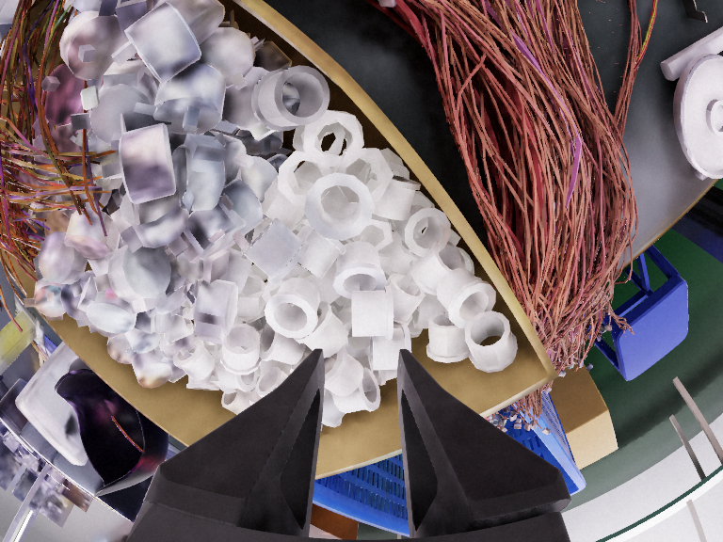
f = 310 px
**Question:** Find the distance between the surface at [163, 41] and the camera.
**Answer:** 2.3 in

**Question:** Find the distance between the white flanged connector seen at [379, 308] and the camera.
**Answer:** 5.1 in

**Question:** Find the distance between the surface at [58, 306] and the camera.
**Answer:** 4.8 in

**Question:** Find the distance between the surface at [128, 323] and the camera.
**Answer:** 4.4 in

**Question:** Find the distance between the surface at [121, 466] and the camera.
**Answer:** 7.2 in

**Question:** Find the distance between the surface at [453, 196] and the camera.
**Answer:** 7.1 in

